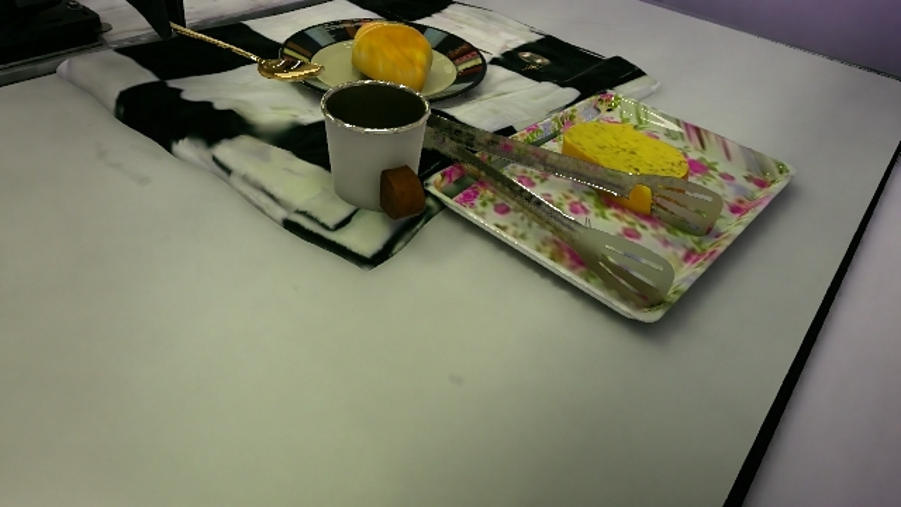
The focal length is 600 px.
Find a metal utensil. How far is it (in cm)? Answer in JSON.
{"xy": [309, 72], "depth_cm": 46.0}
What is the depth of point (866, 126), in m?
0.710
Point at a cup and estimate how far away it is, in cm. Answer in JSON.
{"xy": [377, 149], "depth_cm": 42.0}
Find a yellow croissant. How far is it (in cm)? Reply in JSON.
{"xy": [394, 58], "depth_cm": 60.7}
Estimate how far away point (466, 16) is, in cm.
84.1
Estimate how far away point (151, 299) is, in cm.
39.4
